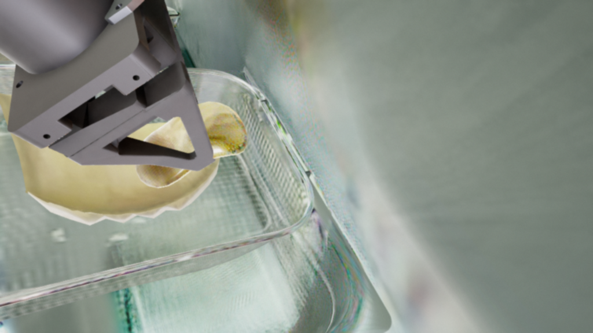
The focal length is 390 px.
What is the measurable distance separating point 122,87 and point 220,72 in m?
0.269

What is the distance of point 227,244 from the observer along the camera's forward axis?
0.270 m

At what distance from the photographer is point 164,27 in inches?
7.56

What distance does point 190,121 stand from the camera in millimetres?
196

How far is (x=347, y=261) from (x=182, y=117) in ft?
0.625

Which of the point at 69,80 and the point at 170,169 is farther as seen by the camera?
the point at 170,169

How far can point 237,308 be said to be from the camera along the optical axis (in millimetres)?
407

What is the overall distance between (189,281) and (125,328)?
0.240 ft

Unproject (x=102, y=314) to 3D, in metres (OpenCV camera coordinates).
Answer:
(-0.189, 0.145, 0.377)

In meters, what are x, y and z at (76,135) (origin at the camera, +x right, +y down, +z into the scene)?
(-0.096, -0.014, 0.170)

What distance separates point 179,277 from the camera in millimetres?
415

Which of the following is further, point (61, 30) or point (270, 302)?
point (270, 302)

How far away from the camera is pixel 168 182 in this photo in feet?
0.797

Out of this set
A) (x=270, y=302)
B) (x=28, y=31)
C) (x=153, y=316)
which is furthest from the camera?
(x=270, y=302)

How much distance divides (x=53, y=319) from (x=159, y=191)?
139mm

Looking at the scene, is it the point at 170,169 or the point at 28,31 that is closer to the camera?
the point at 28,31

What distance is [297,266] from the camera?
1.265ft

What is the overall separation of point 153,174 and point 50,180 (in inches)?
4.45

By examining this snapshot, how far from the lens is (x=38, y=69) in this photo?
163 millimetres

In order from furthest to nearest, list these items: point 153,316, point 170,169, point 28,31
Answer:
point 153,316 → point 170,169 → point 28,31

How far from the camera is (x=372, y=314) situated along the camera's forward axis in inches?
11.51

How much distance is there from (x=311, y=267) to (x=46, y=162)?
23.9cm

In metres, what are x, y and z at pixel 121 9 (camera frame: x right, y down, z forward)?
(-0.071, -0.064, 0.158)
